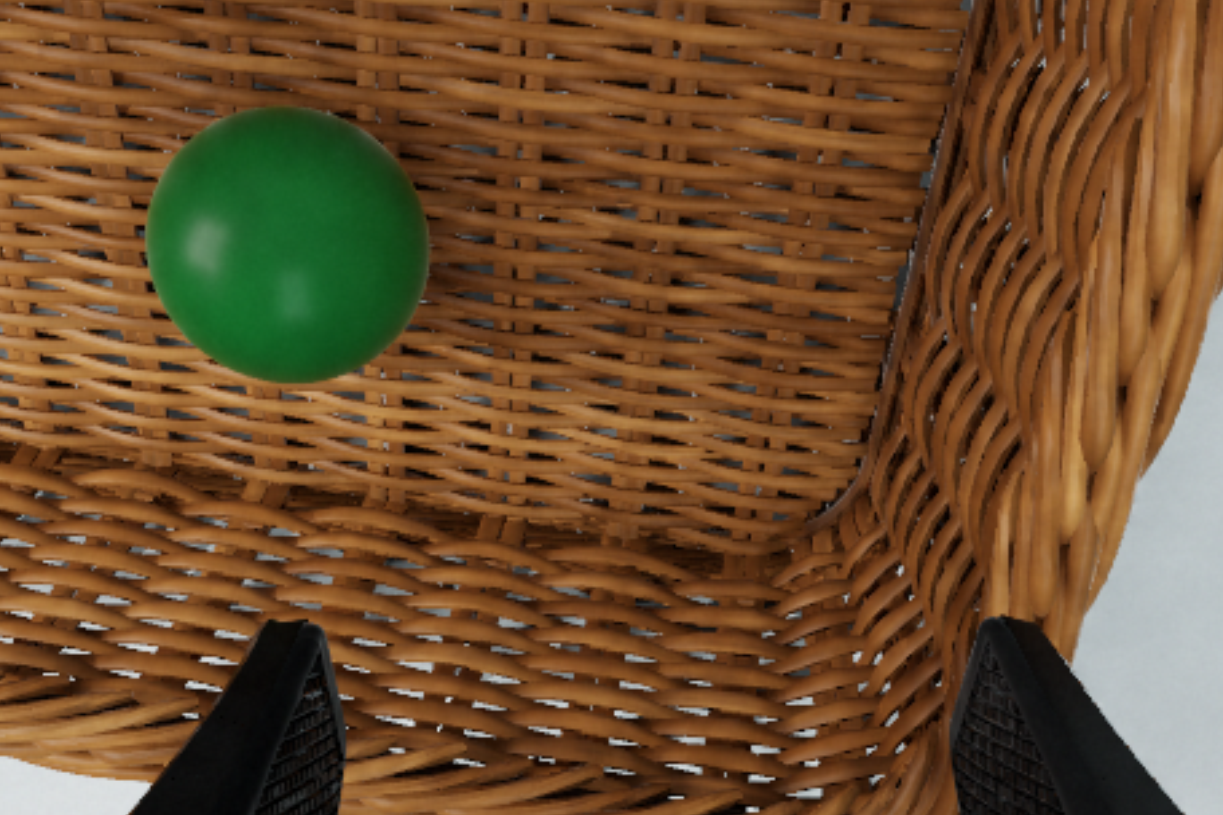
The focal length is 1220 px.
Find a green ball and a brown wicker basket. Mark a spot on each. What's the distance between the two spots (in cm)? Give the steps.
Green ball: at (307, 207), depth ≈ 17.3 cm
Brown wicker basket: at (1039, 435), depth ≈ 15.5 cm
Offset in the image plane ≈ 10.3 cm
Depth offset = 17.3 − 15.5 = 1.8 cm
Distance = √(offset in the image plane² + depth offset²) = √(10.3² + 1.8²) = 10.5 cm
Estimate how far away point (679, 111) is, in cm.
19.5
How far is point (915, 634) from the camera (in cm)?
21.0
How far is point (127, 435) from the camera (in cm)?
24.9
